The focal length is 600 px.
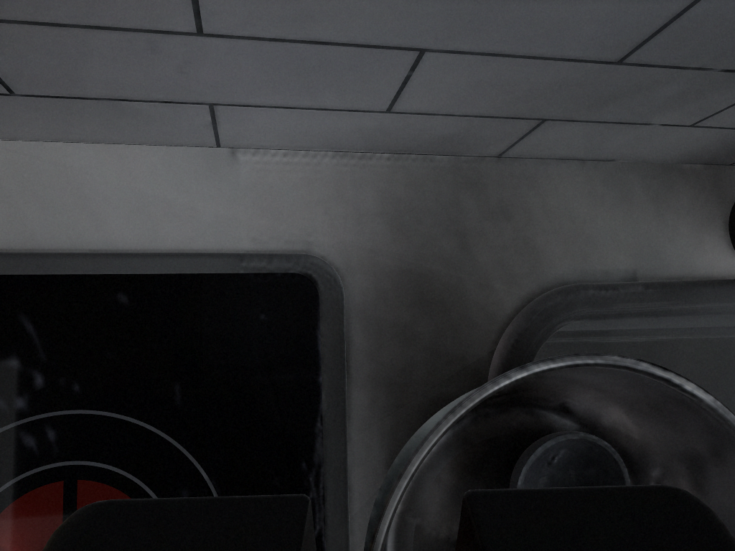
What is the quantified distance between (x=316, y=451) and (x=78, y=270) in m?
0.09

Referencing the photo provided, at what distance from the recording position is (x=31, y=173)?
0.615 feet

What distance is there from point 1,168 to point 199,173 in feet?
0.19

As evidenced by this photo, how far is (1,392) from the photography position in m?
0.17

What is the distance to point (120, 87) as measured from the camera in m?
0.15

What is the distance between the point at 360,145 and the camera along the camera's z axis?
20.2 centimetres

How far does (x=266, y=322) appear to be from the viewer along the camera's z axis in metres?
0.19

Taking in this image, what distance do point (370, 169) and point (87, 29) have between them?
10.4cm

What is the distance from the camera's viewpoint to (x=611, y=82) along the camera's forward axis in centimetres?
15.8

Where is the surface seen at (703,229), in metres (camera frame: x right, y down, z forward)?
(0.131, -0.018, 0.233)

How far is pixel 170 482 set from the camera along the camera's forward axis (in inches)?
7.11

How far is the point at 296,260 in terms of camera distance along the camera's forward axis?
19.6 centimetres

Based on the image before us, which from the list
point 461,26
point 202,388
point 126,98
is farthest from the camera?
point 202,388

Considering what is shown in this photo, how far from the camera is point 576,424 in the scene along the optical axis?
0.643ft

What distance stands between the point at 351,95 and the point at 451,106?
3.0cm

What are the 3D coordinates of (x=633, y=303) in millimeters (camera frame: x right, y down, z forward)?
(96, 10, 217)

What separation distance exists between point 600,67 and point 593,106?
0.086ft

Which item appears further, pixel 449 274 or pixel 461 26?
pixel 449 274

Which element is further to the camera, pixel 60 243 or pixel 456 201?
pixel 456 201

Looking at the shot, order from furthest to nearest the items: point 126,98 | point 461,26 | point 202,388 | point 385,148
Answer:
point 385,148, point 202,388, point 126,98, point 461,26

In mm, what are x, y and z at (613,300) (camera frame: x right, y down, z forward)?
(88, 9, 215)

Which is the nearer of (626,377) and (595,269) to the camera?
(626,377)

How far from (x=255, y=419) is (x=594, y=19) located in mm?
143
